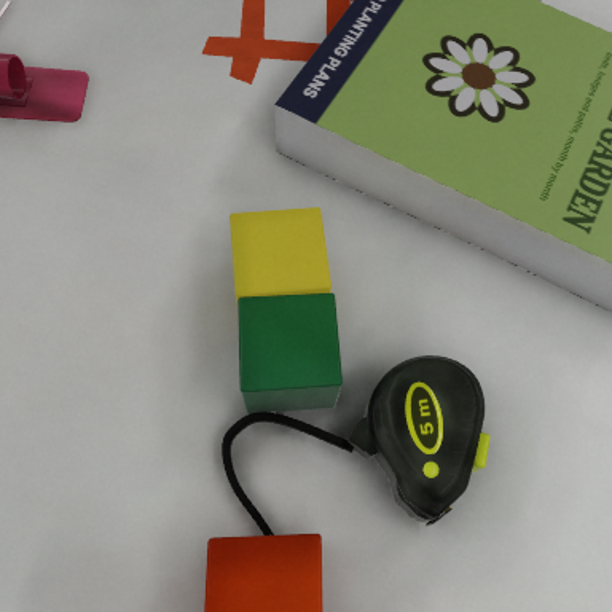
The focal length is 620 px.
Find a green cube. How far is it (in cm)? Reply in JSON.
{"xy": [290, 325], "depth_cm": 31.0}
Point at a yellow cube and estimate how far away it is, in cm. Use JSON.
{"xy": [274, 243], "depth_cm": 32.7}
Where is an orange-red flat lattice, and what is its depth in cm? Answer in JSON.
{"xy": [243, 54], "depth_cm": 43.9}
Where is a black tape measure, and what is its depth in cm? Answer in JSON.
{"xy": [413, 410], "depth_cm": 31.2}
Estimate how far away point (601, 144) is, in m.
0.382
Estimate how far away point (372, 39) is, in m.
0.396
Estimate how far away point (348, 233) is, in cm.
39.2
